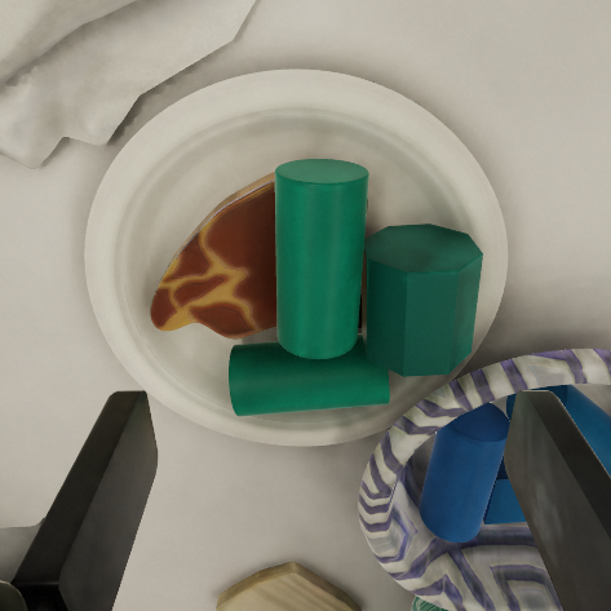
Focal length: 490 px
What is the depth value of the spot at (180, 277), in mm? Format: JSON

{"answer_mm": 175}

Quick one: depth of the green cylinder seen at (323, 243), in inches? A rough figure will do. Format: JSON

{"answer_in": 5}

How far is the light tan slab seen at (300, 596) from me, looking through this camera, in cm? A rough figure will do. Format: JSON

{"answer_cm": 29}

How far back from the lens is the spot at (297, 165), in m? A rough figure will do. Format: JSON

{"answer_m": 0.15}

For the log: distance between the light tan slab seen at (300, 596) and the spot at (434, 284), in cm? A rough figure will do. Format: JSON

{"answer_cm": 23}

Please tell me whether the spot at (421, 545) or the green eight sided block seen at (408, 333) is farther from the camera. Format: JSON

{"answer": "spot at (421, 545)"}

